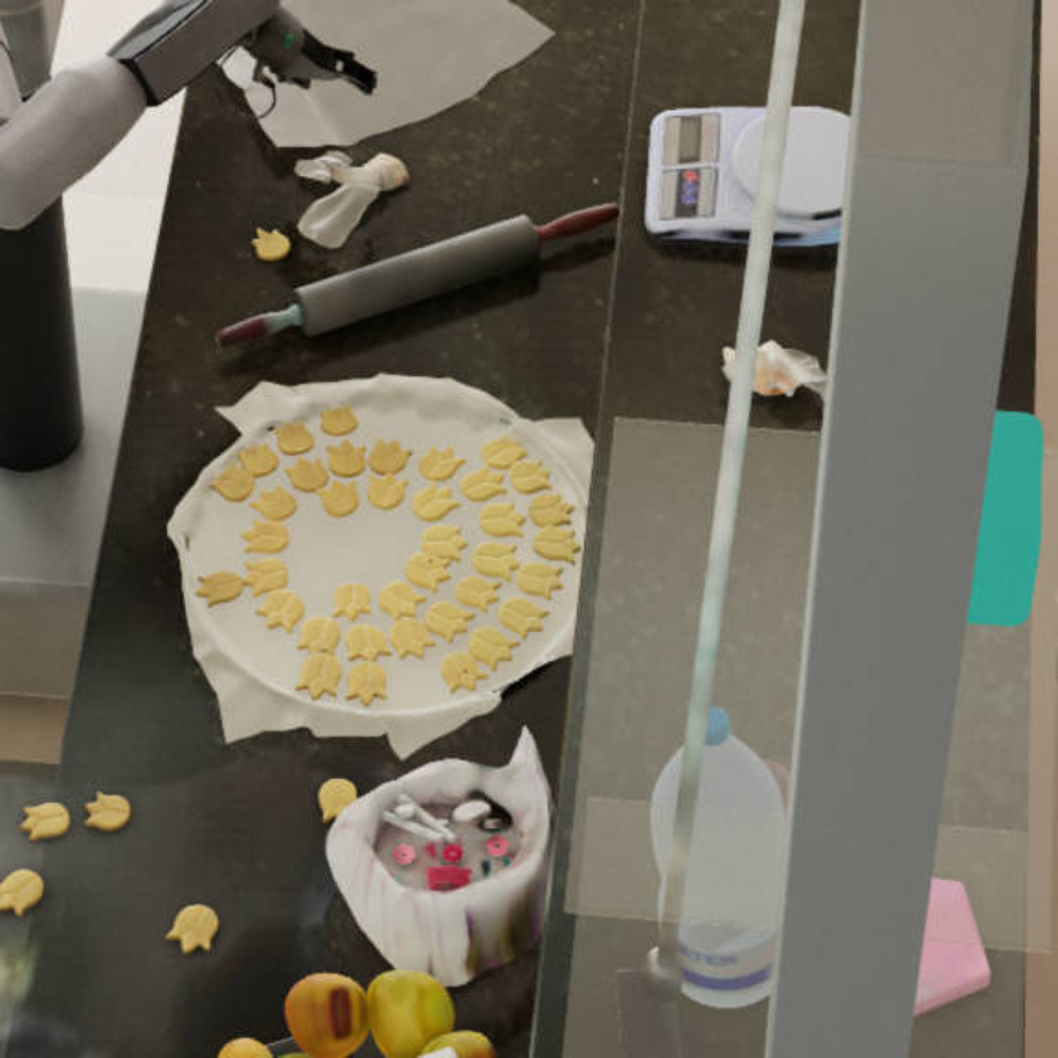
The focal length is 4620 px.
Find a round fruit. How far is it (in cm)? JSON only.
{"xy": [344, 1012], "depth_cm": 404.0}
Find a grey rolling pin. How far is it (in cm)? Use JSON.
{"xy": [390, 289], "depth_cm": 465.8}
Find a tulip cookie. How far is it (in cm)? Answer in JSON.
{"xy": [13, 897], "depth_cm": 423.8}
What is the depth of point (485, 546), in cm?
448.6
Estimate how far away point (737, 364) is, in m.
3.262
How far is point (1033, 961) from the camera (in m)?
5.220
